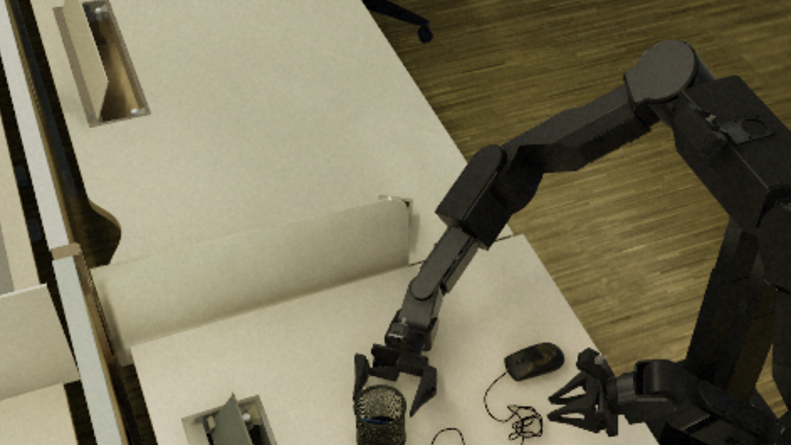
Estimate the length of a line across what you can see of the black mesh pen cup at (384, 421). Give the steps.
Physical size ≈ 7.9 cm
Opposite edges: (356, 421), (404, 421)
Size in pixels = 404 − 356 = 48 px
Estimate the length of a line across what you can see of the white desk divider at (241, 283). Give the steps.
Physical size ≈ 57.2 cm
Opposite edges: (105, 317), (409, 242)
Size in pixels = √((409 − 105)² + (317 − 242)²) = 313 px
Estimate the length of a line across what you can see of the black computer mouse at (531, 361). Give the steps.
Physical size ≈ 11.1 cm
Opposite edges: (505, 369), (563, 352)
Size in pixels = √((563 − 505)² + (369 − 352)²) = 60 px
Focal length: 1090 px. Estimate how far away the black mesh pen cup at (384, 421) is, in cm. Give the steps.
Depth = focal length × physical size / size in pixels = 1090 × 7.9 / 48 = 179.4 cm
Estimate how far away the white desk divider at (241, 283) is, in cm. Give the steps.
Depth = focal length × physical size / size in pixels = 1090 × 57.2 / 313 = 199.2 cm
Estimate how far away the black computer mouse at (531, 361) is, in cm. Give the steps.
Depth = focal length × physical size / size in pixels = 1090 × 11.1 / 60 = 201.7 cm
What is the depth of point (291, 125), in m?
2.49
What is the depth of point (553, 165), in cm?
200.9
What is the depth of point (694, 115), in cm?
167.2
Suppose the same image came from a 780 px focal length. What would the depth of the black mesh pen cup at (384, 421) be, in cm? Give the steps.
Depth = focal length × physical size / size in pixels = 780 × 7.9 / 48 = 128.4 cm
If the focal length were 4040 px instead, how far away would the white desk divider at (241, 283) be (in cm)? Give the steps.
Depth = focal length × physical size / size in pixels = 4040 × 57.2 / 313 = 738.3 cm
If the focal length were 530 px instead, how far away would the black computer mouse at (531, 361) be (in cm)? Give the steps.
Depth = focal length × physical size / size in pixels = 530 × 11.1 / 60 = 98.0 cm
